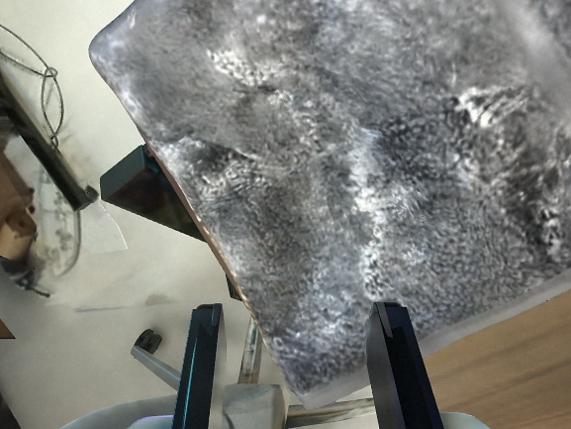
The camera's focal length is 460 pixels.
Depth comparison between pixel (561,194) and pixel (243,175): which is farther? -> Pixel (243,175)
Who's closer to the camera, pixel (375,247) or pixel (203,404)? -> Pixel (203,404)
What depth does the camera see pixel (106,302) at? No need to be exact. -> 51 inches
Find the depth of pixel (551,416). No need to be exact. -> 12 inches
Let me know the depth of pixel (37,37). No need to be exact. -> 46 inches
